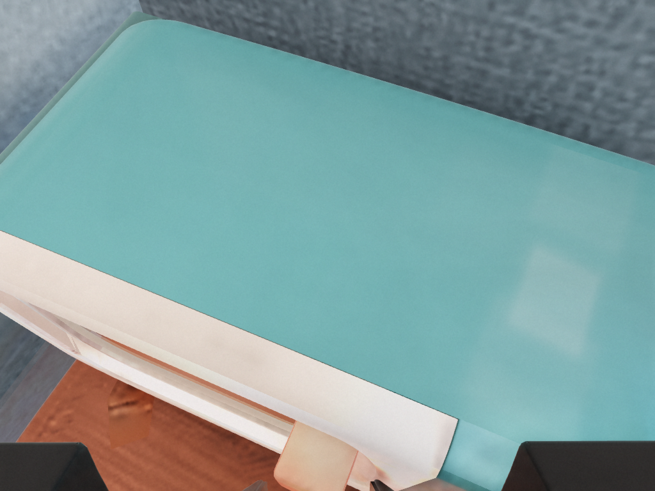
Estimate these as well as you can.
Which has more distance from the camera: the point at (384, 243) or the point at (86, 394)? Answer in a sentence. Seen from the camera, of the point at (86, 394) and the point at (384, 243) the further one is the point at (86, 394).
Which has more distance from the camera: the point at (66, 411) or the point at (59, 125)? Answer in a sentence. Seen from the camera, of the point at (59, 125) and the point at (66, 411) the further one is the point at (66, 411).
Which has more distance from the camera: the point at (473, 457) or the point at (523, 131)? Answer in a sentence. Seen from the camera, of the point at (523, 131) and the point at (473, 457) the further one is the point at (523, 131).
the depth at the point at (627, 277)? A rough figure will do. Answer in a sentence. In camera coordinates, the point at (627, 277) has a depth of 12 cm.
